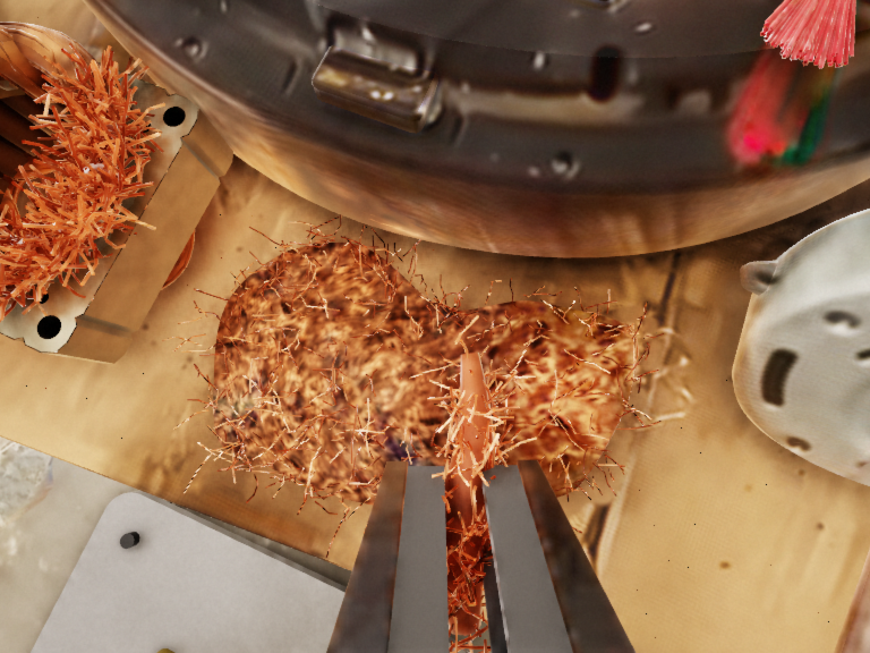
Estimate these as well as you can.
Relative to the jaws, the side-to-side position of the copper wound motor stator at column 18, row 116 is 5.1in to the left.
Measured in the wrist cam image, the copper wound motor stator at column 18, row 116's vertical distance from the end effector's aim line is 3.4in up.
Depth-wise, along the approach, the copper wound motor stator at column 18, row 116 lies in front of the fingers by 2.6in.
